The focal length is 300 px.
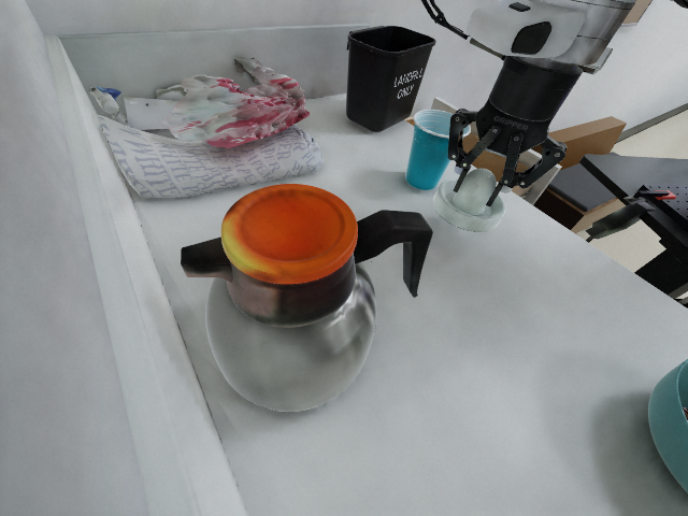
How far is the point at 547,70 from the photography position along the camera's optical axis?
29.0 centimetres

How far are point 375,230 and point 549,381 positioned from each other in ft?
0.95

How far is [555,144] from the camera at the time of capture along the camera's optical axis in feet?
1.14

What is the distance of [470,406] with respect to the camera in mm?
317

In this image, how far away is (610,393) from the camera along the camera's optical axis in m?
0.34

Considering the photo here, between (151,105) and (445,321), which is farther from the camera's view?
(151,105)

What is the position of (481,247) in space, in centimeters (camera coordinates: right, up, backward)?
(21.9, 1.6, -47.9)

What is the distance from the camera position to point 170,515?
127 mm

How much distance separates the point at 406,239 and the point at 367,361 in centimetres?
16.3

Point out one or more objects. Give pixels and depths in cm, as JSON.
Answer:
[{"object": "black landfill bin", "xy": [393, 82], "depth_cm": 60.6}, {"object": "blue cup", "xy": [430, 169], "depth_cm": 52.2}, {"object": "round dish", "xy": [472, 218], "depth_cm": 40.8}, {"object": "steel coffee pot", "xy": [313, 363], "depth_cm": 22.3}]

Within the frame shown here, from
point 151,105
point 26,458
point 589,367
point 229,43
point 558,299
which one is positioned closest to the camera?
point 26,458

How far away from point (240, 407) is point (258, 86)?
50.9 centimetres

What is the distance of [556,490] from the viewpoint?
0.28 m

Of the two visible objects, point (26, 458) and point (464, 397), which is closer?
point (26, 458)

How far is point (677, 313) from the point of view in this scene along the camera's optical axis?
1.426 ft

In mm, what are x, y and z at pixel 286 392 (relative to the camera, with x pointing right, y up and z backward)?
(-45, -107, -237)

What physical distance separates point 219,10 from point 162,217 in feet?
1.37

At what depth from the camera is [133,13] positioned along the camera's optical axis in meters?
0.50
